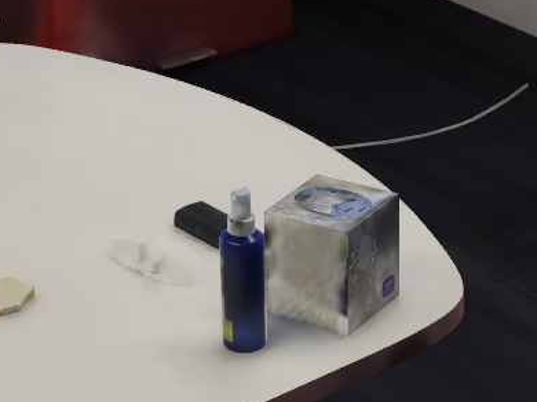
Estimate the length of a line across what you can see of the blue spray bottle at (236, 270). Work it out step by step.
True span: about 5.0 cm
Edge pixels: (220, 271), (265, 269)
Span in the image = sqrt((265 - 220)^2 + (271 - 269)^2) = 45 px
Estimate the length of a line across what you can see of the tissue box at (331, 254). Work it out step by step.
True span: about 18.2 cm
Edge pixels: (331, 177), (331, 331)
Span in the image = 331 - 177 = 154 px
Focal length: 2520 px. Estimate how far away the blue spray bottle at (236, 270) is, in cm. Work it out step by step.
Distance = focal length * true span / span in the image = 2520 * 5.0 / 45 = 280.0 cm
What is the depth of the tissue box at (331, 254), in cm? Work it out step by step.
Distance = focal length * true span / span in the image = 2520 * 18.2 / 154 = 297.8 cm
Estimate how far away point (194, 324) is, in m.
2.877
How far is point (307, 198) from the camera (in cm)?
286.9
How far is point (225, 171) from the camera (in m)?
3.239
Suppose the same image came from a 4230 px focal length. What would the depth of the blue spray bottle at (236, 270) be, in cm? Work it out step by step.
Distance = focal length * true span / span in the image = 4230 * 5.0 / 45 = 470.0 cm
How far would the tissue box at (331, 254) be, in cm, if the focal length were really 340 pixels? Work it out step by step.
Distance = focal length * true span / span in the image = 340 * 18.2 / 154 = 40.2 cm
